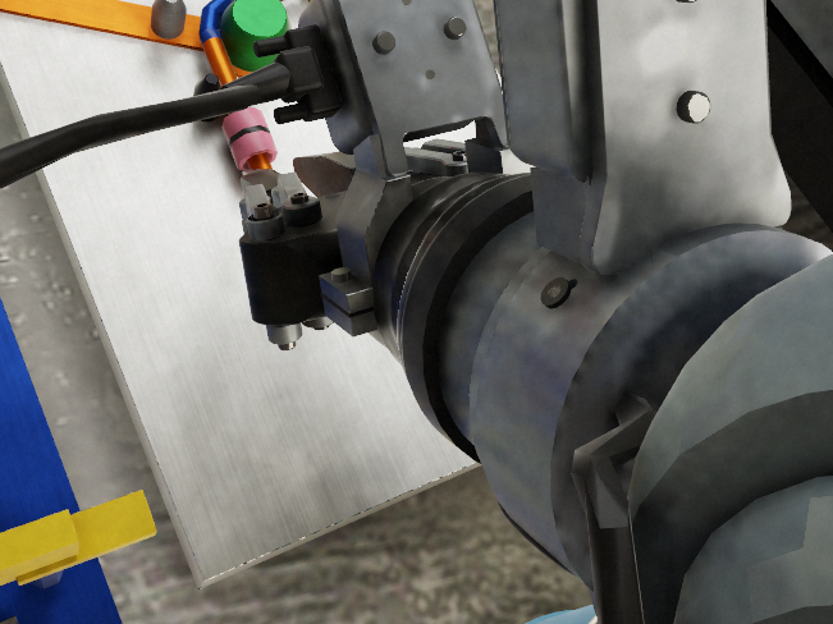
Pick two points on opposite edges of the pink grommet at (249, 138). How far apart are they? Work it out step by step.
Actual span ≈ 1.7 cm
Opposite edges: (229, 146), (269, 131)
Span in pixels = √((269 − 229)² + (146 − 131)²) = 43 px
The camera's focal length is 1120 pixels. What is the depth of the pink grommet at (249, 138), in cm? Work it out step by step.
Distance from the camera = focal length × actual span ÷ span in pixels = 1120 × 1.7 ÷ 43 = 44.3 cm
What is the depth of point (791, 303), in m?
0.150
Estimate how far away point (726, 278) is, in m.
0.192
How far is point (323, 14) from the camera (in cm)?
28.2
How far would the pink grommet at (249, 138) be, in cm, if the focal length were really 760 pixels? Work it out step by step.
Distance from the camera = focal length × actual span ÷ span in pixels = 760 × 1.7 ÷ 43 = 30.0 cm
